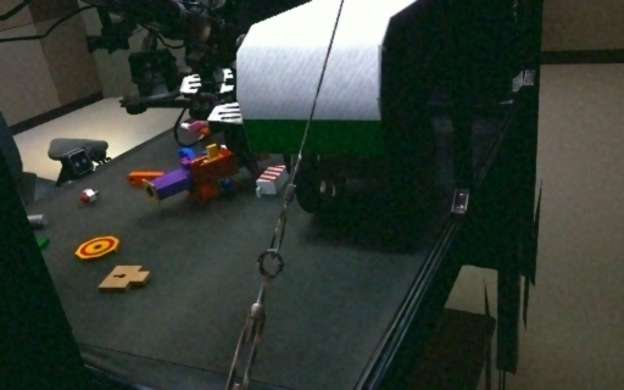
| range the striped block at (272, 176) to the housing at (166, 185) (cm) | 16.8 |
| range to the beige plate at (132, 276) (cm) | 71.9 |
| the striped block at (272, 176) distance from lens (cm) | 91.6 |
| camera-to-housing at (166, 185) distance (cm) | 87.2 |
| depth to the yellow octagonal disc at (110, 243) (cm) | 81.7 |
